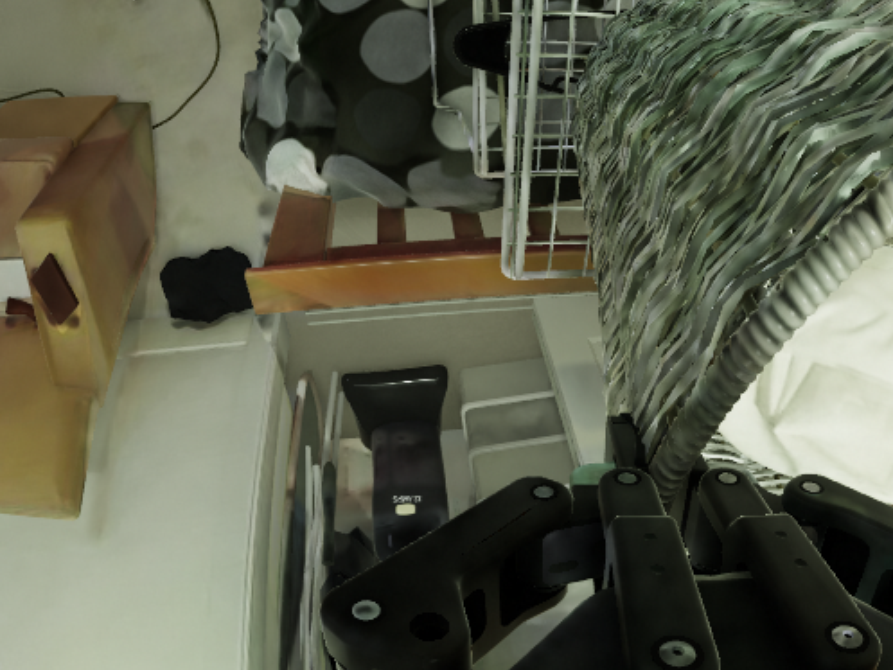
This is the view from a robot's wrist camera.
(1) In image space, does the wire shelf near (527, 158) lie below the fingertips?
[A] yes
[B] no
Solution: B
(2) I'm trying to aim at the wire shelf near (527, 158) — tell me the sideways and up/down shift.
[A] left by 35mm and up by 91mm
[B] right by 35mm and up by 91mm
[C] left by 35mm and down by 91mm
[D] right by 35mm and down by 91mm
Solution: A
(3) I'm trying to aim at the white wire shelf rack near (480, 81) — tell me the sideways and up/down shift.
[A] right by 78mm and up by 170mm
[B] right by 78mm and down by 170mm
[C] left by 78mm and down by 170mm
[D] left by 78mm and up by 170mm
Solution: D
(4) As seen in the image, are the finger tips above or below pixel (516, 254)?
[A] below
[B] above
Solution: A
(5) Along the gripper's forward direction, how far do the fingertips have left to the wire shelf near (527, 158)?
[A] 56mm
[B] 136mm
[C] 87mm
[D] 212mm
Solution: D
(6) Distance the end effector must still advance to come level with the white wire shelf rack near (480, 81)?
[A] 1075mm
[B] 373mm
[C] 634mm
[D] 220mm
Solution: B
